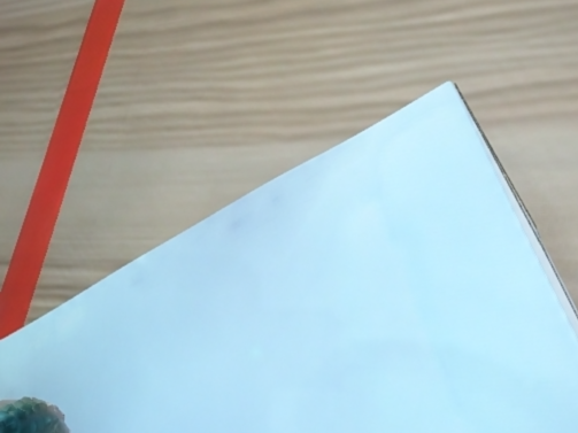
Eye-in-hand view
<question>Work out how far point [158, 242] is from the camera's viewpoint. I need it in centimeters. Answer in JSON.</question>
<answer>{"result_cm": 28.0}</answer>
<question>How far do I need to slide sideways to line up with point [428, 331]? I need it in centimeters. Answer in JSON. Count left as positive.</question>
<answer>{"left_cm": -1.2}</answer>
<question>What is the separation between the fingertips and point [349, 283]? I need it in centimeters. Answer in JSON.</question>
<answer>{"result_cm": 2.8}</answer>
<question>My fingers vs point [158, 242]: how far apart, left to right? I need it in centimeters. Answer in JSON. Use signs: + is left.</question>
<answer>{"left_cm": 7.8}</answer>
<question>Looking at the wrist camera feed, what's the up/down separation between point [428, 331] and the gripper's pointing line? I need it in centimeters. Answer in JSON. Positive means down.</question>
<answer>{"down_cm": -0.7}</answer>
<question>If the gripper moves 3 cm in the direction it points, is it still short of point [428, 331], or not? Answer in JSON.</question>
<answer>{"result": false}</answer>
